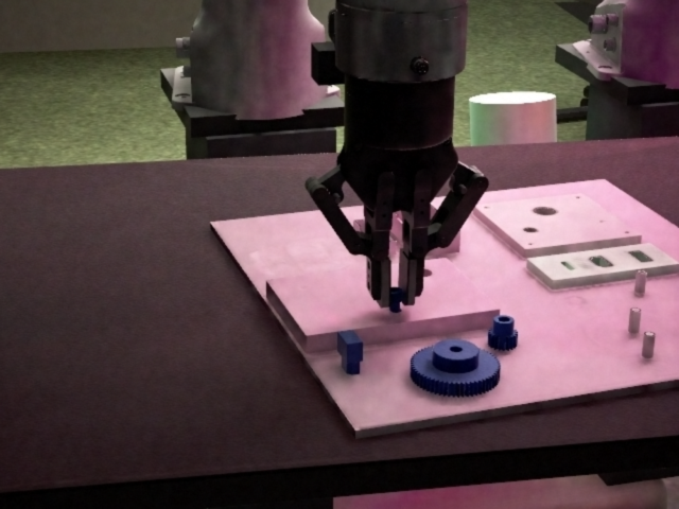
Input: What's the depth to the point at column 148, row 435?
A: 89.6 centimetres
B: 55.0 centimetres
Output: A
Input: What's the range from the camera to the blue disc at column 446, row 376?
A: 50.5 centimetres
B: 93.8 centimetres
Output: B
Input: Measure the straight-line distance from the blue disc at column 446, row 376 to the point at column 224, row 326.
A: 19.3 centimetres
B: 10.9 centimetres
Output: A
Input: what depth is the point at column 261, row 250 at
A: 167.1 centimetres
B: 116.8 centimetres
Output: B
